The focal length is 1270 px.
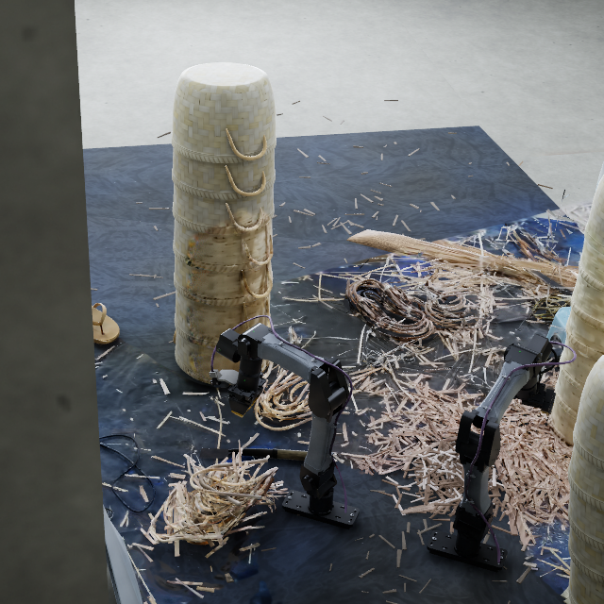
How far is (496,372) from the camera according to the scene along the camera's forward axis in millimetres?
3949

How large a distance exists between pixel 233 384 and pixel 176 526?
1.288ft

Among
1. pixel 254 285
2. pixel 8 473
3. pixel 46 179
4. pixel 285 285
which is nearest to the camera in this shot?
pixel 46 179

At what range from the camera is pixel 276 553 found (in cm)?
325.5

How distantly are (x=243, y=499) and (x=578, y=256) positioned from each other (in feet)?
6.132

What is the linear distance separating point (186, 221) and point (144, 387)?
555 millimetres

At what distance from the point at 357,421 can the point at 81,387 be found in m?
1.714

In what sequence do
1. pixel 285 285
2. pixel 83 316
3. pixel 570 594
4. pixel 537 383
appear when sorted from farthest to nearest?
1. pixel 285 285
2. pixel 537 383
3. pixel 570 594
4. pixel 83 316

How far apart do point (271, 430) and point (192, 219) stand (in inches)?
25.57

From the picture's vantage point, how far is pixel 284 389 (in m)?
3.780

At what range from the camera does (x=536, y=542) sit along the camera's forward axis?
3.332 m

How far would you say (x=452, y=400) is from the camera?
3.798m

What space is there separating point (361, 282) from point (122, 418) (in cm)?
98.8

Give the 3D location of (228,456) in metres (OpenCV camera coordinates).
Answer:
(-0.205, 0.433, 3.562)

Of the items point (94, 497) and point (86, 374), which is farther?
point (94, 497)

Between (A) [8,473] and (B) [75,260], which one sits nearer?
(B) [75,260]

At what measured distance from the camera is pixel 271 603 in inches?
122.54

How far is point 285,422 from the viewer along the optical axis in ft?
12.135

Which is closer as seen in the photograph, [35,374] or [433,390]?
[35,374]

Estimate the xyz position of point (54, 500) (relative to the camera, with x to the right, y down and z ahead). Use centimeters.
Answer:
(-43.3, 34.7, 222.0)

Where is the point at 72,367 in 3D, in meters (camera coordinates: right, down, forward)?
(-0.375, 0.107, 2.073)

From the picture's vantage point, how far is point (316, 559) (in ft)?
10.646

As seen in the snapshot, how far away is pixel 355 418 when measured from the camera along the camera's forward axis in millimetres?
3728
